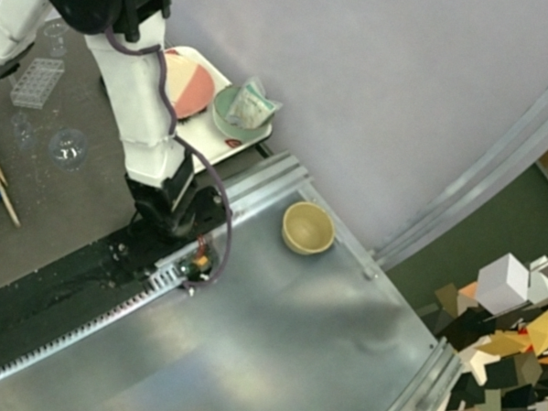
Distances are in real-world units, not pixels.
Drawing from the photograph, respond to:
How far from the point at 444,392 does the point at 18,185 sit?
0.872m

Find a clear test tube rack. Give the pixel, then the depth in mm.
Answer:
(46,65), 578 mm

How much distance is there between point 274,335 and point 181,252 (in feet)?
0.649

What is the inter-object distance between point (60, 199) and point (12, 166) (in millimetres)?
132

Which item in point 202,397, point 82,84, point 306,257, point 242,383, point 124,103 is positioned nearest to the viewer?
point 124,103

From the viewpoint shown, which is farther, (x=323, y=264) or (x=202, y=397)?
(x=323, y=264)

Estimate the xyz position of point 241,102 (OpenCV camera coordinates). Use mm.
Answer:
(-62, -205, 644)

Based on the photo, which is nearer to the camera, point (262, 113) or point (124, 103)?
point (124, 103)

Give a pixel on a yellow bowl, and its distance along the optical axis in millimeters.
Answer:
(311, 236), 608 millimeters

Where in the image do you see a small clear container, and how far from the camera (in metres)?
[26,127], 0.470 metres

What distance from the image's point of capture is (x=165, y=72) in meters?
0.273

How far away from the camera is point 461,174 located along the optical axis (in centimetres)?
44.7

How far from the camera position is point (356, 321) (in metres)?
0.553

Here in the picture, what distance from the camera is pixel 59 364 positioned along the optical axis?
1.219ft

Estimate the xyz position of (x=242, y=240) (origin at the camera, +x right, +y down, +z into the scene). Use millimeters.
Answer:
(-52, 59, 566)

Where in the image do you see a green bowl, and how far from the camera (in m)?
[226, 96], 0.661 m

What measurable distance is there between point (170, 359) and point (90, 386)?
0.412 ft

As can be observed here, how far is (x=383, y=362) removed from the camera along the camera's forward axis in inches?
20.81

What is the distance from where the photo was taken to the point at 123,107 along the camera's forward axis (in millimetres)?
297

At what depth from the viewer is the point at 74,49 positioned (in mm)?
669

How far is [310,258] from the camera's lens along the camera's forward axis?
588 mm
